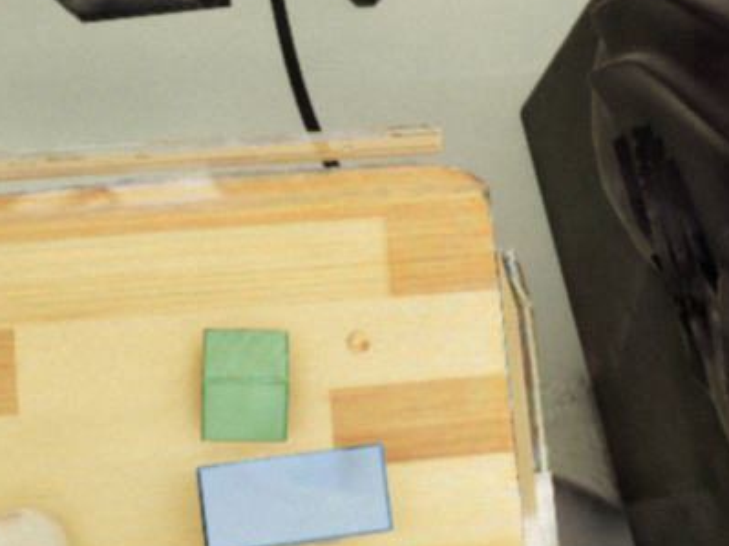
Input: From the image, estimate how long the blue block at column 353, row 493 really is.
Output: 6.0 cm end to end.
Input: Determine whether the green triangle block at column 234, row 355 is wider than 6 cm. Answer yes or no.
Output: No
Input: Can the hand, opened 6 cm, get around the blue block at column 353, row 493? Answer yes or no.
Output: Yes
